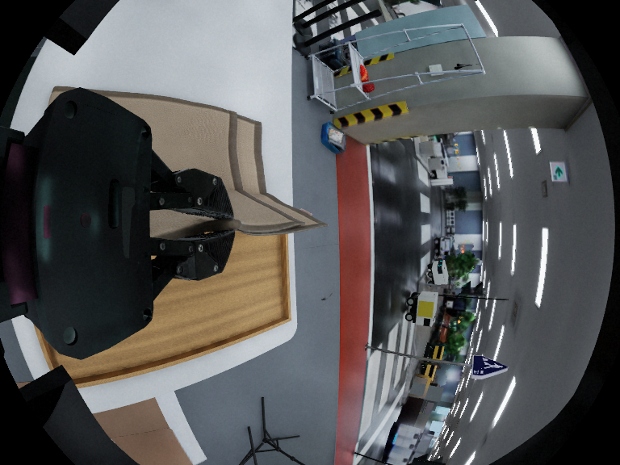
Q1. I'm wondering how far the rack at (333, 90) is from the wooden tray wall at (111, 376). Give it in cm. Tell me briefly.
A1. My estimate is 215.4 centimeters.

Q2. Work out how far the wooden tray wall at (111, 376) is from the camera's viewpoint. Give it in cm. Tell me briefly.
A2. 19.7 centimeters.

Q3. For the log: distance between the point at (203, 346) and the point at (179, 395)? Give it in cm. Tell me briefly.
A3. It's about 108.7 centimeters.

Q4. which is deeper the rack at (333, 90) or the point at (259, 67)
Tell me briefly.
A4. The rack at (333, 90) is the farther one.

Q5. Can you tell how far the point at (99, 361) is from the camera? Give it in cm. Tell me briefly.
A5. I'd say 19.6 centimeters.

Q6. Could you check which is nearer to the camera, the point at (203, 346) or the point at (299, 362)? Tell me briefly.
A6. Going with the point at (203, 346).

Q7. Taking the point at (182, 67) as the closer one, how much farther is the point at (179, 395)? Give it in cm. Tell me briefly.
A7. The gap is 62.2 centimeters.

